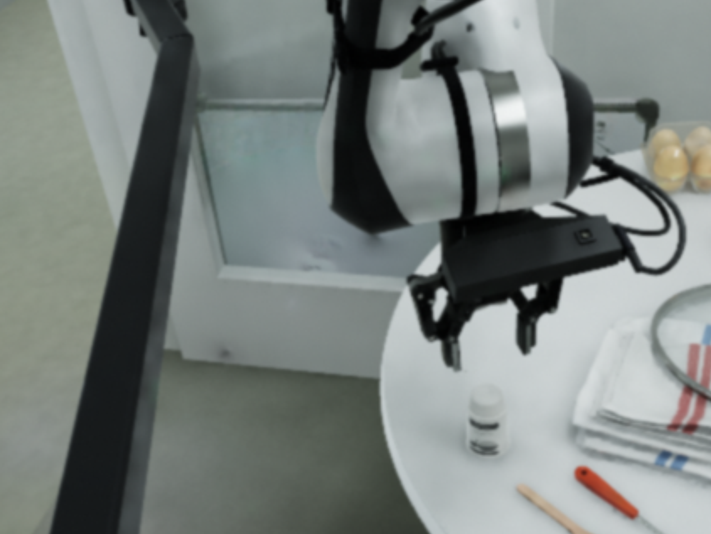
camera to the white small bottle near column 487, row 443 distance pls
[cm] About 91.6 centimeters
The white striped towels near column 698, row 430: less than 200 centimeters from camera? Yes
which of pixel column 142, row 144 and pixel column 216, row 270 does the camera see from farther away Pixel column 216, row 270
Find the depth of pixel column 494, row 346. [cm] About 106.3 centimeters
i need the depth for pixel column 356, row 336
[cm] About 202.8 centimeters
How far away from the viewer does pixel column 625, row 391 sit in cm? About 93.0 centimeters
